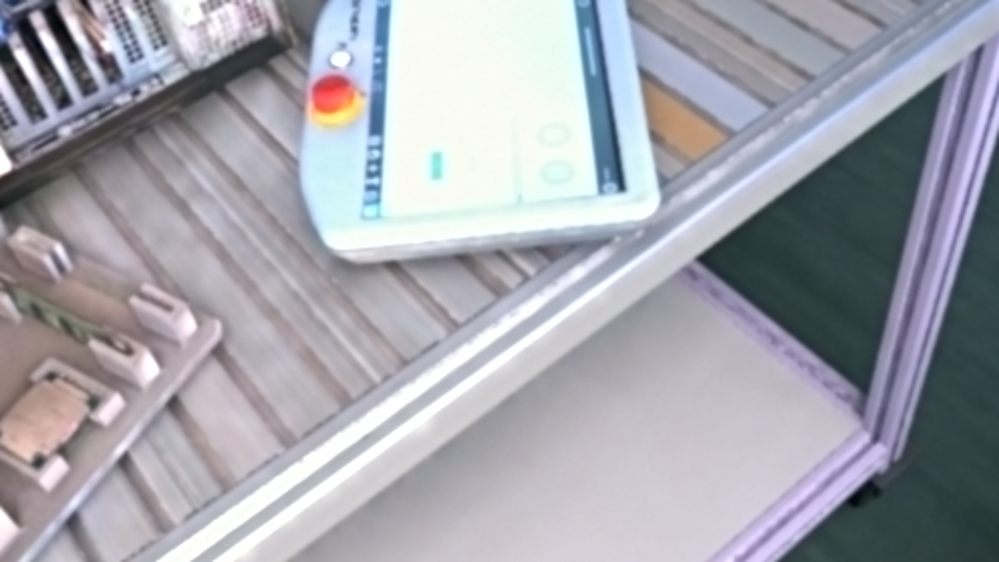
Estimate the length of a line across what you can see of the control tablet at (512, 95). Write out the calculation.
Actual span ≈ 22.9 cm
Edges: (304, 119), (638, 82)
Span in pixels = √((638 − 304)² + (119 − 82)²) = 336 px
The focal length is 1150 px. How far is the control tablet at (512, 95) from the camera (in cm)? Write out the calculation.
Distance from the camera = focal length × actual span / span in pixels = 1150 × 22.9 / 336 = 78.4 cm
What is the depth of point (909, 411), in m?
1.335
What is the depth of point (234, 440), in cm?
67.2
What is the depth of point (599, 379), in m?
1.472
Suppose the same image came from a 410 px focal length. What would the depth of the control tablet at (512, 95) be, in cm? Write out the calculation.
Distance from the camera = focal length × actual span / span in pixels = 410 × 22.9 / 336 = 27.9 cm
